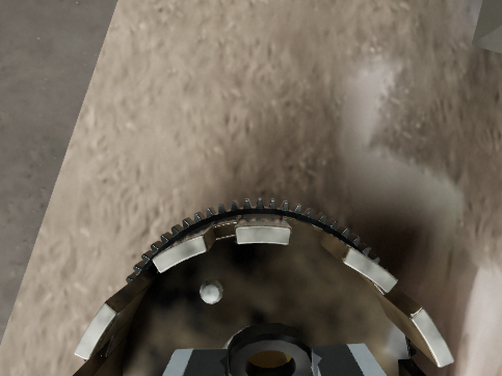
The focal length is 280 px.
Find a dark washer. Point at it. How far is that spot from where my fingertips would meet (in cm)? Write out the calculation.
Where the fingertips would meet: pixel (270, 369), depth ≈ 7.8 cm
Dark washer: pixel (268, 340), depth ≈ 7.0 cm
Ahead = object depth − fingertip depth = 7.0 − 7.8 = -0.8 cm
Right of the fingertips ≈ -0.1 cm
Down from the fingertips ≈ -1.3 cm
Total distance = √(ahead² + right² + down²) = √((-0.8)² + (-0.1)² + (-1.3)²) = 1.5 cm
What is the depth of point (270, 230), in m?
0.074
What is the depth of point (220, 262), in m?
0.100
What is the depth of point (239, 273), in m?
0.100
